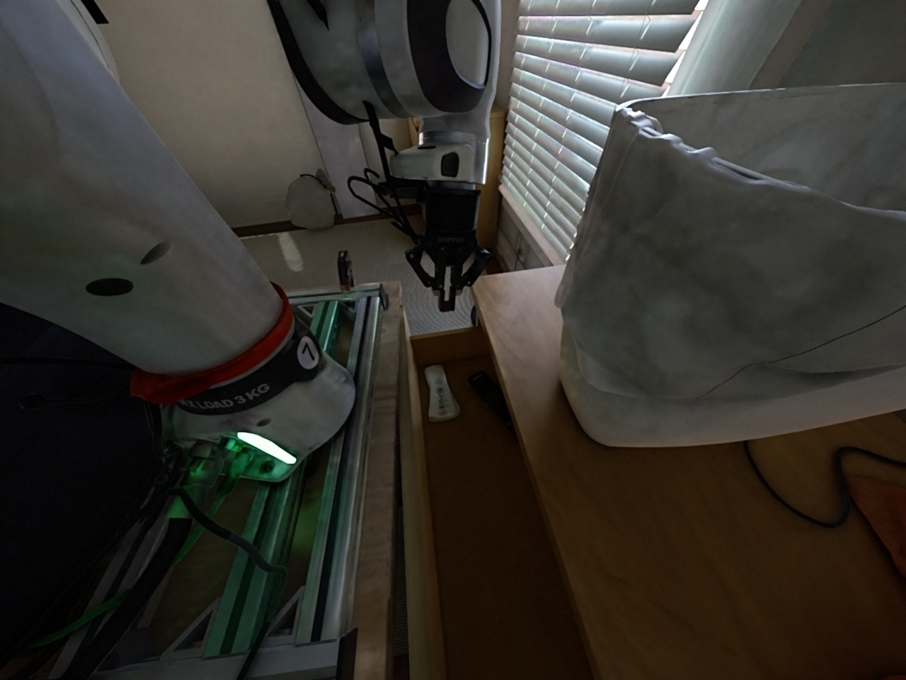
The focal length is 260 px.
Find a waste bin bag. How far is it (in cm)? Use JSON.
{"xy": [673, 299], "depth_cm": 12.3}
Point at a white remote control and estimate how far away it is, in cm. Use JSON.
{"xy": [441, 400], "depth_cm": 56.9}
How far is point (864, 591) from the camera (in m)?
0.235
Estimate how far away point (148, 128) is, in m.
0.118
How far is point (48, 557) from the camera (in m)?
0.249
